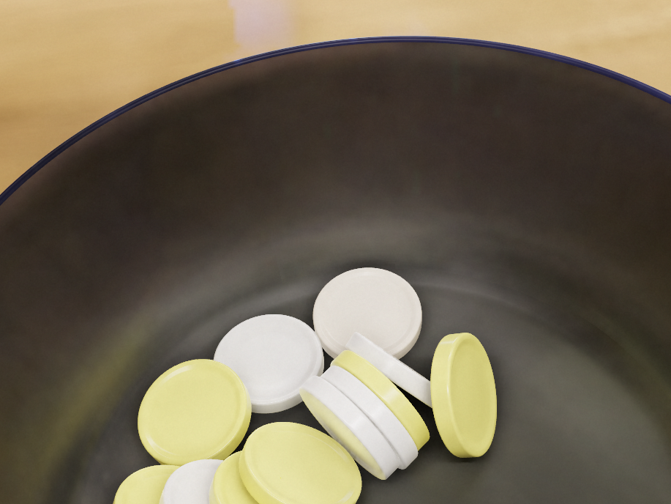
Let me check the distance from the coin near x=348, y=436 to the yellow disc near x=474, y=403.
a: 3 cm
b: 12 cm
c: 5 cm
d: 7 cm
a
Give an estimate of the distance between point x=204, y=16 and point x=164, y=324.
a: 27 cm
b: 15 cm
b
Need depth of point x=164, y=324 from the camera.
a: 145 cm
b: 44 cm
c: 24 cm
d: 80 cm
c
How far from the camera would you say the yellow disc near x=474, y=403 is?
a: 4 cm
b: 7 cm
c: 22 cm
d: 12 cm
c
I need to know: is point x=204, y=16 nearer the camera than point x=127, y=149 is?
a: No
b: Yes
a
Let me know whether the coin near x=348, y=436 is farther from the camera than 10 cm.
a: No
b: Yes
b
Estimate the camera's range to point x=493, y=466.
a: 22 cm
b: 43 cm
a
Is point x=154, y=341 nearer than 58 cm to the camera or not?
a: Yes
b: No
a
